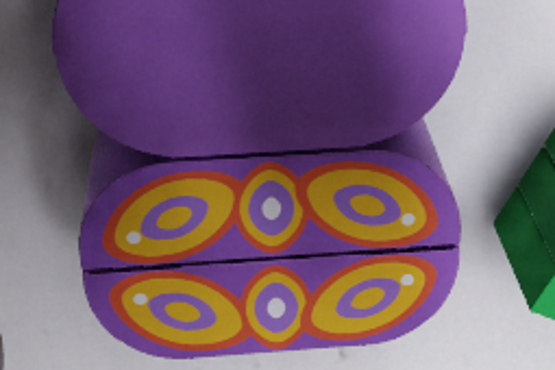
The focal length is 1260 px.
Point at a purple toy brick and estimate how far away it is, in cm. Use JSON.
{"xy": [388, 210], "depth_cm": 21.1}
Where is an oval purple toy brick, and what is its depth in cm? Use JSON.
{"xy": [314, 38], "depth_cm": 19.5}
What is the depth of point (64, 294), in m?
0.248
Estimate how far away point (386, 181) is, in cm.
20.8
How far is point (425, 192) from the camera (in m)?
0.210
